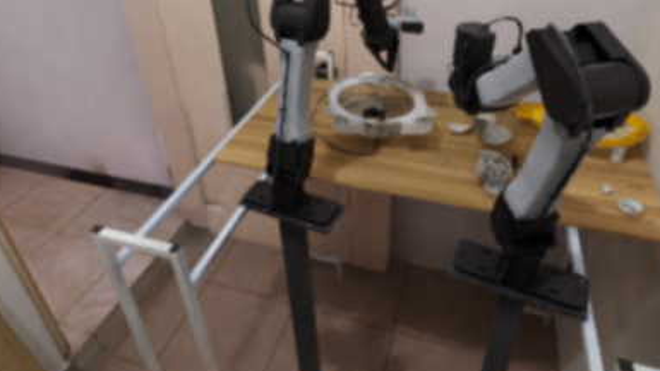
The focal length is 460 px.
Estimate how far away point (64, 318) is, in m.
1.738
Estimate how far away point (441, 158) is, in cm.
106.8
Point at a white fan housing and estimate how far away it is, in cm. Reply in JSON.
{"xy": [408, 126], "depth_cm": 103.9}
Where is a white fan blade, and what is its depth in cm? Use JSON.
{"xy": [496, 131], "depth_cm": 112.6}
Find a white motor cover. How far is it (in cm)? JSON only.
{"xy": [492, 160], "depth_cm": 99.5}
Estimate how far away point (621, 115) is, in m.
0.528
